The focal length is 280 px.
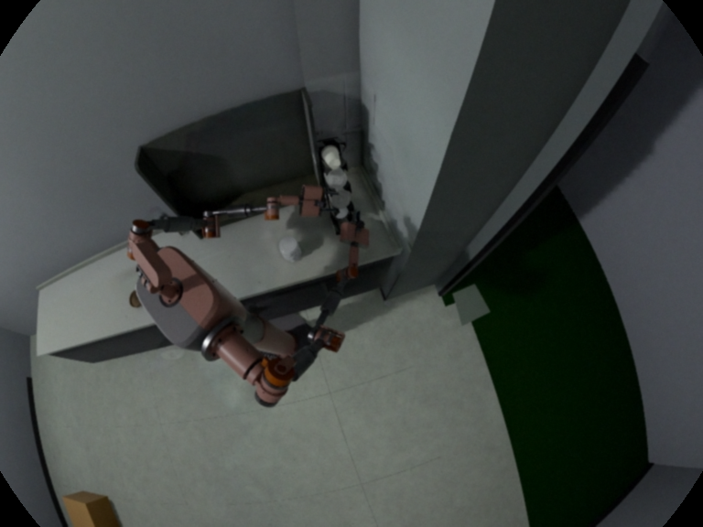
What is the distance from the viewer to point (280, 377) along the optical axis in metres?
0.649

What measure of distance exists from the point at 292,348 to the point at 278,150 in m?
1.386

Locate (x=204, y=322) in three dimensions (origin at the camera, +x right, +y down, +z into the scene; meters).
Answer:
(-0.392, 0.157, 0.669)

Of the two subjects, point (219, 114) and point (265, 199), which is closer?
point (219, 114)

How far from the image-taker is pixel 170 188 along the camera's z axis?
1205 millimetres

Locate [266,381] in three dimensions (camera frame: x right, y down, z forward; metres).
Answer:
(-0.216, 0.303, 0.654)

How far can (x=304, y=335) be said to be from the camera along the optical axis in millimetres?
2114

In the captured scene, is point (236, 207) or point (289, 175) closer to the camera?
point (236, 207)

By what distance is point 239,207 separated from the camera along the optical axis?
115.0 centimetres

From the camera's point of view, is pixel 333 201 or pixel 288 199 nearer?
pixel 288 199

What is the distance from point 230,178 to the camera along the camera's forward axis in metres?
1.356

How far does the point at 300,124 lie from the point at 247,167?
14.35 inches

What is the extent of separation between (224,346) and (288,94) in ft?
3.268

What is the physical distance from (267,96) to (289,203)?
0.485 metres

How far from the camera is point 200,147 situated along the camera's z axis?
1.097 meters

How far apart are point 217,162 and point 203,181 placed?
15.4 cm

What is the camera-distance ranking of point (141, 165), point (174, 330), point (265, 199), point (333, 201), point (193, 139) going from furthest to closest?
point (265, 199) → point (333, 201) → point (193, 139) → point (141, 165) → point (174, 330)

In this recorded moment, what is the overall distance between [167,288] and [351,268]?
0.751 m

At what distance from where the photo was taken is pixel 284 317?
2166 mm

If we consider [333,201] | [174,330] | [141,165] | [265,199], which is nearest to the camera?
[174,330]

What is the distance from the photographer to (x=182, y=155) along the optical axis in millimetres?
1091

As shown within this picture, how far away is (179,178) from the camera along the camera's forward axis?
1.207 meters

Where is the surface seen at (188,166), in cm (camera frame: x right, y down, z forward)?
(-80.2, -47.4, 116.4)
